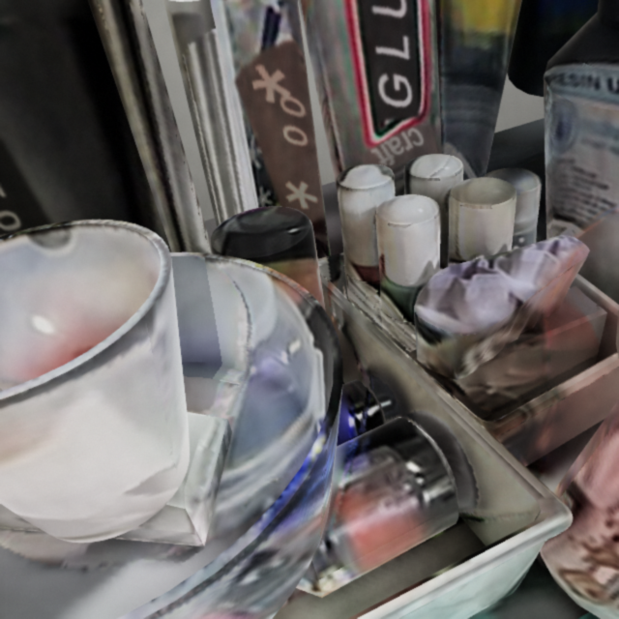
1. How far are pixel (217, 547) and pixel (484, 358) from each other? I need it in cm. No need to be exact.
About 8 cm
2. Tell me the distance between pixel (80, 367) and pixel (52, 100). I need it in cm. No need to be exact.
About 9 cm
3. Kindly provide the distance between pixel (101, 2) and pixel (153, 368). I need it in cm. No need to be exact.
About 9 cm
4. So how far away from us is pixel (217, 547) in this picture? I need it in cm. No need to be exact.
About 10 cm
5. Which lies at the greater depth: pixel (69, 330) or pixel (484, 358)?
Pixel (484, 358)
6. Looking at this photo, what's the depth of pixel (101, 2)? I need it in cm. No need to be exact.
About 12 cm
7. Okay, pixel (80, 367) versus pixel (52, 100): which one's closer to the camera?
Pixel (80, 367)
